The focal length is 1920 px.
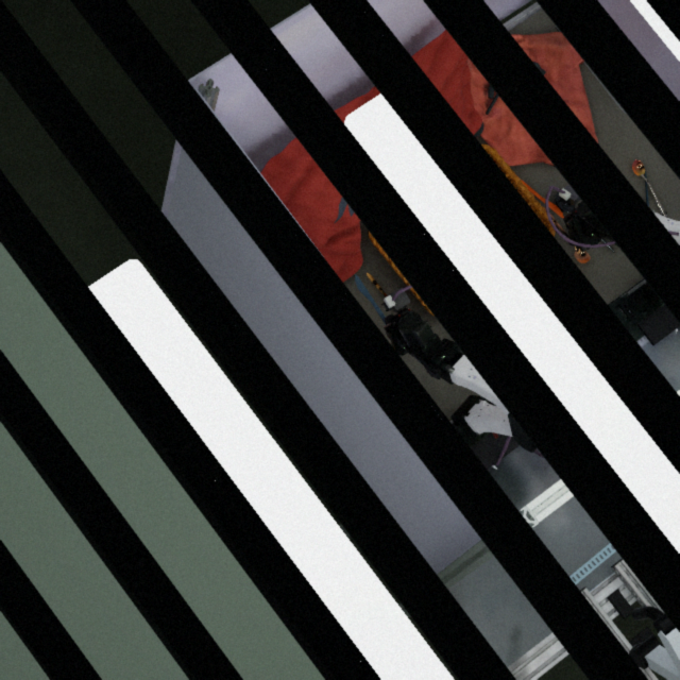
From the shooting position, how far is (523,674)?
4.42m

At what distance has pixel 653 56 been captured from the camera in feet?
15.56

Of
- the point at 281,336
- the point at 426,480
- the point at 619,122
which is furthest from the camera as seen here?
the point at 619,122

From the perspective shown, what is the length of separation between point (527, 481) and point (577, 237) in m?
0.60

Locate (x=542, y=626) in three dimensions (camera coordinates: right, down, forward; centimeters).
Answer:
(47.0, 66.5, 445.8)

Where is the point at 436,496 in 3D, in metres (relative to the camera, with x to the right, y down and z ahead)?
(0.196, 0.319, 3.911)

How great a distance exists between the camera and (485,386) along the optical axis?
4.20m

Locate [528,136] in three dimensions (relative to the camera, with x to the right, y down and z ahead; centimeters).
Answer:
(46.9, -50.6, 476.8)

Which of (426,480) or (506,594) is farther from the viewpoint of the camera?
(506,594)

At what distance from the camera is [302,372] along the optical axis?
4210mm

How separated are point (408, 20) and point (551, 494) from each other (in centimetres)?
134.6

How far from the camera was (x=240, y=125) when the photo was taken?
4.21 m

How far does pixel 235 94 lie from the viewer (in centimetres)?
397.4

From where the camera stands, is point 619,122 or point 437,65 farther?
point 619,122

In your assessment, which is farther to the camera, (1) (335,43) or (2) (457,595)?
(2) (457,595)

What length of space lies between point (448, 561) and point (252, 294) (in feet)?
2.35

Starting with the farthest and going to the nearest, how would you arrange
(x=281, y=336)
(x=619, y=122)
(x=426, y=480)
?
(x=619, y=122)
(x=281, y=336)
(x=426, y=480)

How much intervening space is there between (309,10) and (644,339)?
136.8cm

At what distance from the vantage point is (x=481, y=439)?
179.08 inches

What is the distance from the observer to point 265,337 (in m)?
4.30

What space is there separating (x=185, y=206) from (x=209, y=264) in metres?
0.17

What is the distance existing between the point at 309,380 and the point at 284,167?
20.41 inches

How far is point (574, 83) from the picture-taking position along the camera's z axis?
15.884ft
